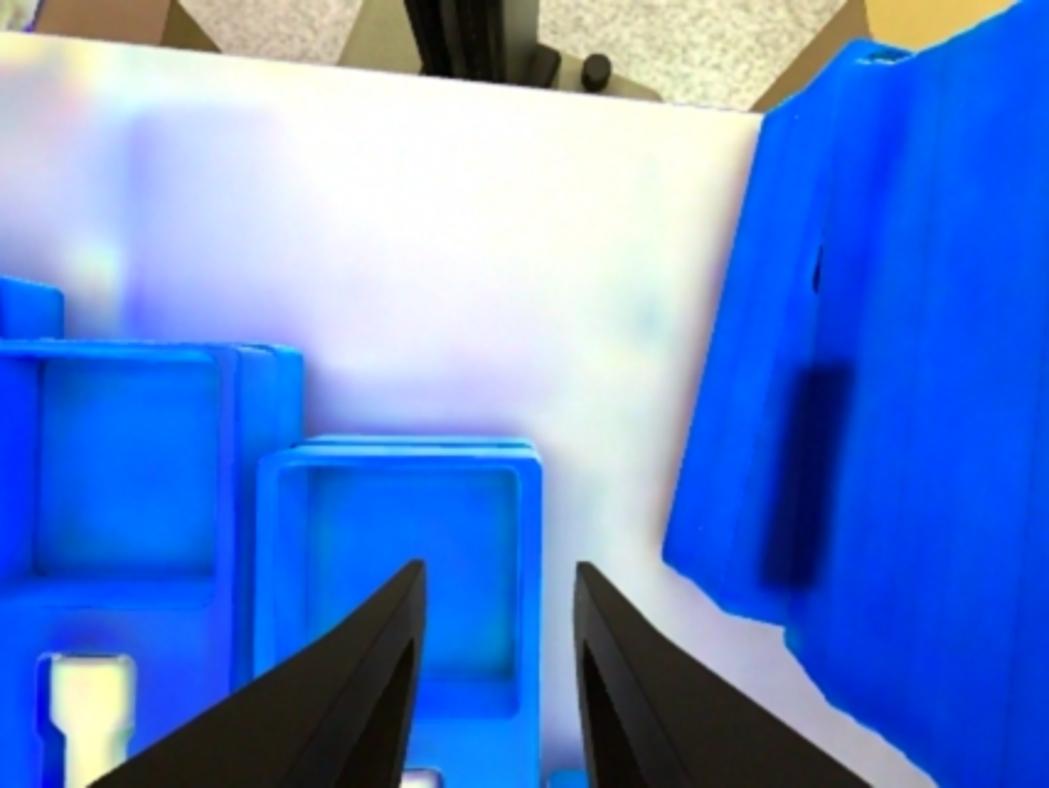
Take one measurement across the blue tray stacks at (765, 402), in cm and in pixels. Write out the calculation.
Real size ≈ 15.8 cm
Edges: (718, 607), (849, 42)
Size in pixels = √((849 - 718)² + (607 - 42)²) = 580 px
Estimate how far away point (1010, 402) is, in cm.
10.2
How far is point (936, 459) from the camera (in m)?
0.115
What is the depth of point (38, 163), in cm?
19.3
